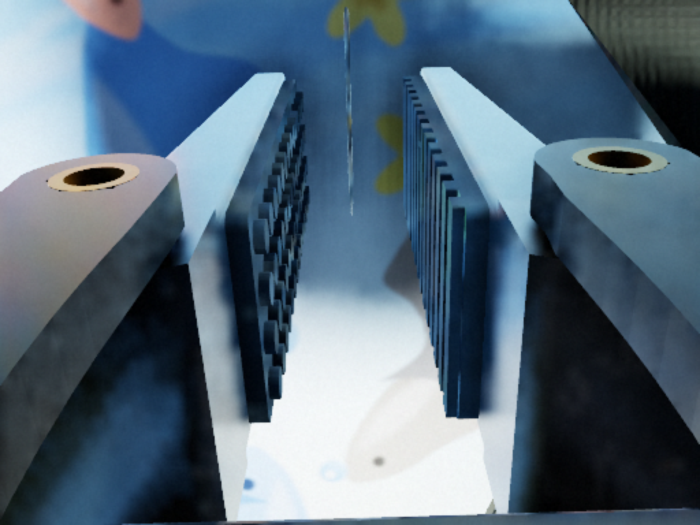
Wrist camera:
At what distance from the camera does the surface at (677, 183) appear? 42 mm
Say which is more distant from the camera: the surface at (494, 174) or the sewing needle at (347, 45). the sewing needle at (347, 45)
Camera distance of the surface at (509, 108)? 120 mm
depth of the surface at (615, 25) 80 mm
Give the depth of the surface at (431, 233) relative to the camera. 75 mm
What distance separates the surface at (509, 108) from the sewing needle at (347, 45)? 30 mm
